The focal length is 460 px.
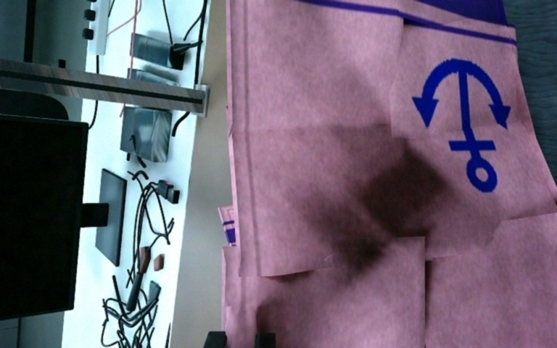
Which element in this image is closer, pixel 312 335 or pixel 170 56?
pixel 312 335

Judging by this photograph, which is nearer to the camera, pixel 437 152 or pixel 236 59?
pixel 236 59

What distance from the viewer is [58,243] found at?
43.05 inches

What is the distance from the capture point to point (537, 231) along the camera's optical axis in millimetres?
231

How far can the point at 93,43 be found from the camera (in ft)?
4.12

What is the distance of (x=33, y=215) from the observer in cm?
104.9

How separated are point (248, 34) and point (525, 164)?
0.548 feet

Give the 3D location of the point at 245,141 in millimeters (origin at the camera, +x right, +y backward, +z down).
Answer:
(-14, -194, -14)

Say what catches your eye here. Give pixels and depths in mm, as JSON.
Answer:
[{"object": "small black box", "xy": [168, 187], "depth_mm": 909}]

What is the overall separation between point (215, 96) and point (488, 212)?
0.63 metres

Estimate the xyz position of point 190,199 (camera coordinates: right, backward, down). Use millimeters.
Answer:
(-165, -859, 47)

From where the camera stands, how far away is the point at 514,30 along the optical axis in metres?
0.27

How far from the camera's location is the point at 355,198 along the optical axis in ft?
0.67

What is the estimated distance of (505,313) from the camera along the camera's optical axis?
21.7cm

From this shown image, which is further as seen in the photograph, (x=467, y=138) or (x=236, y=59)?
(x=467, y=138)

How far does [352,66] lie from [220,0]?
643 mm

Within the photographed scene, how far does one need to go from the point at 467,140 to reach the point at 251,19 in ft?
0.43

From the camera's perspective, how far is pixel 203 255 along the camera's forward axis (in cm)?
81.5
